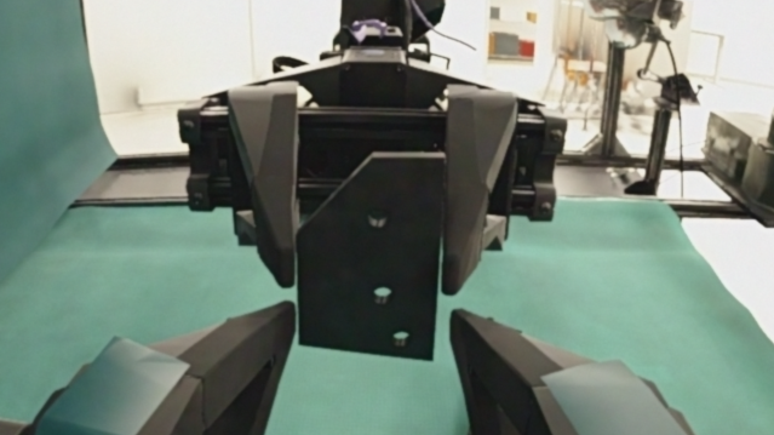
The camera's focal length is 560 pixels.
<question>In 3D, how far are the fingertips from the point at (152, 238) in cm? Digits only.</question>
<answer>44.6</answer>
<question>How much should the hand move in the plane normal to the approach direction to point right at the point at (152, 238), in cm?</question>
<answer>left 24.0 / down 14.6</answer>
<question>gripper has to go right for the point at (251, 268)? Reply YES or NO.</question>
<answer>NO</answer>
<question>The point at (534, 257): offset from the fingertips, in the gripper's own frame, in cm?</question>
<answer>right 14.0 / down 14.7 / forward 32.0</answer>
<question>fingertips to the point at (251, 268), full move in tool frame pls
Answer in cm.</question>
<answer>left 12.0 / down 14.9 / forward 29.3</answer>
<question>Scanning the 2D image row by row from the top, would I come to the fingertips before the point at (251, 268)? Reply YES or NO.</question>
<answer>NO</answer>
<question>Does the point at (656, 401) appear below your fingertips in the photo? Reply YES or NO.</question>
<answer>YES</answer>
